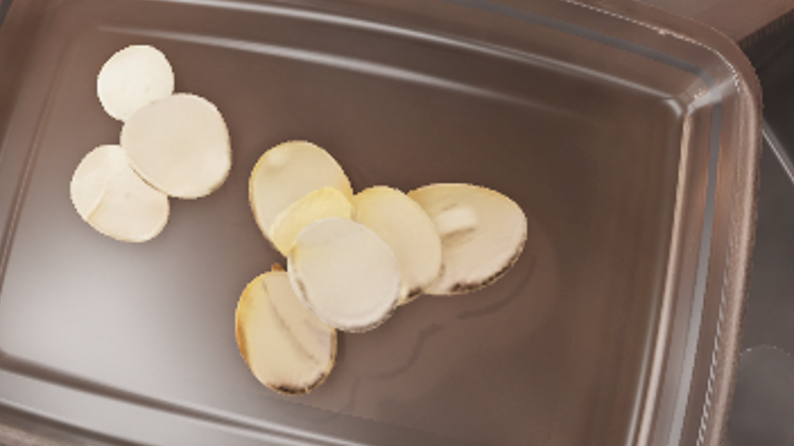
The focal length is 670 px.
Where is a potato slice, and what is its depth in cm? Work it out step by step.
Position in the image: (261, 329)
Endpoints: (243, 292), (320, 383)
Span in pixels = √((320 − 243)² + (383 − 292)²) = 119 px
True span ≈ 4.6 cm
Distance = focal length × true span / span in pixels = 670 × 4.6 / 119 = 25.9 cm
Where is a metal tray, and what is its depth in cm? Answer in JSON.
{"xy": [347, 32], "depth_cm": 27.3}
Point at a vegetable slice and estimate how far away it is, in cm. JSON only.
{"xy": [125, 213], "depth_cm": 25.9}
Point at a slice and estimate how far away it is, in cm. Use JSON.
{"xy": [301, 179], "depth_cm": 25.8}
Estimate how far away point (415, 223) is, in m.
0.258
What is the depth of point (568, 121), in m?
0.272
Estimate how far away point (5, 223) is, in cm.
26.2
